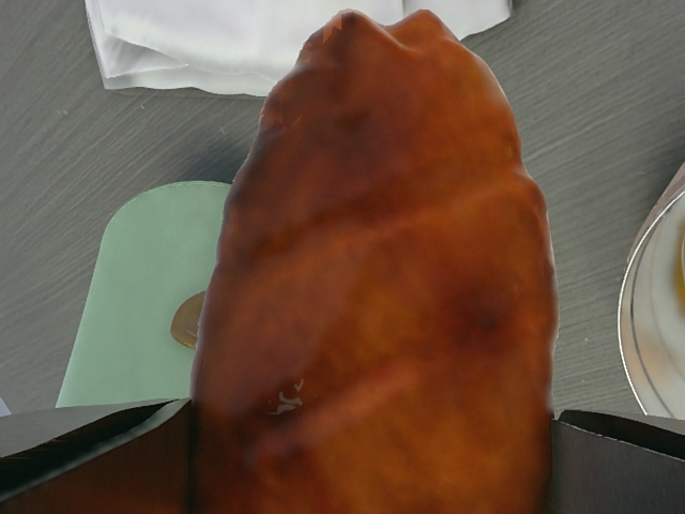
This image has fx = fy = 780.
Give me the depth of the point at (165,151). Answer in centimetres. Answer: 42.8 cm.
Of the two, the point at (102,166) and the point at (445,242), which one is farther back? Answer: The point at (102,166).
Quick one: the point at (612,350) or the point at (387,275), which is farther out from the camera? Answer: The point at (612,350).
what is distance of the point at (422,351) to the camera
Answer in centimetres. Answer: 7.6 cm.
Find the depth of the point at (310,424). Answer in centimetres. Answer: 7.4 cm.
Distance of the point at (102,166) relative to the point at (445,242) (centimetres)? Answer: 41.7 cm.
